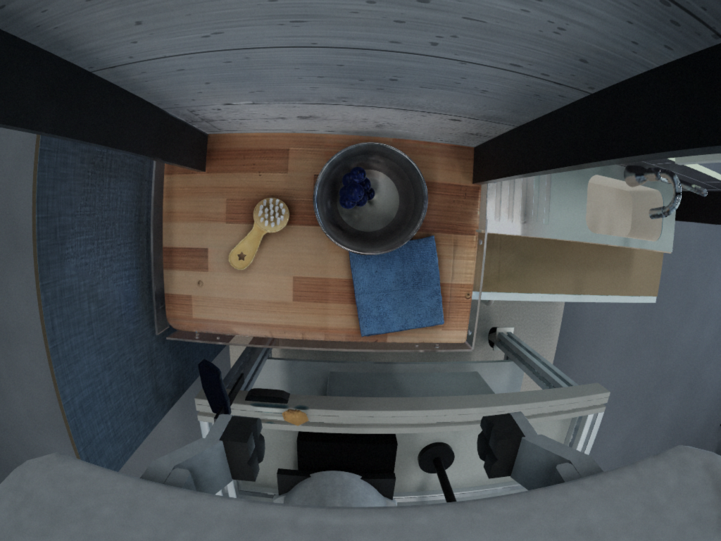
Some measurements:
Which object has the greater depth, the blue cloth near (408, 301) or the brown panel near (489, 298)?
the brown panel
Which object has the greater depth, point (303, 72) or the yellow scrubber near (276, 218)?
the yellow scrubber near (276, 218)
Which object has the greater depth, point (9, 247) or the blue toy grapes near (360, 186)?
point (9, 247)
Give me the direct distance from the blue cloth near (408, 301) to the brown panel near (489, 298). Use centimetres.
16.5 cm
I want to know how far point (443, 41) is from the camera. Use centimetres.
14.7 cm
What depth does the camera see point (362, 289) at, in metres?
0.411 m
